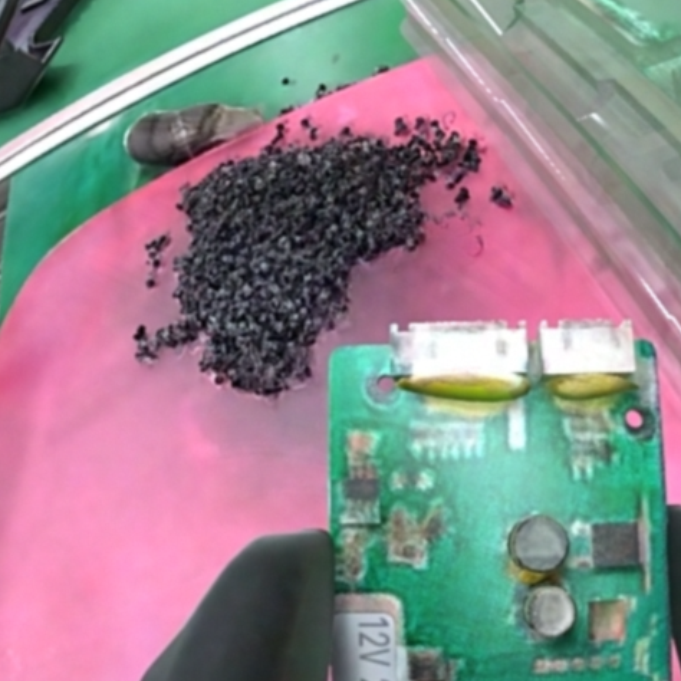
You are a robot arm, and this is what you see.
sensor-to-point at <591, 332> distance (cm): 9
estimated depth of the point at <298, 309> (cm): 24
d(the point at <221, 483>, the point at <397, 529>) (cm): 14
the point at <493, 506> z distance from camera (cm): 9
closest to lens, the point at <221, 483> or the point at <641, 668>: point at <641, 668>
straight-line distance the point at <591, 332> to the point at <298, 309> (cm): 16
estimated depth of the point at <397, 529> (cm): 9
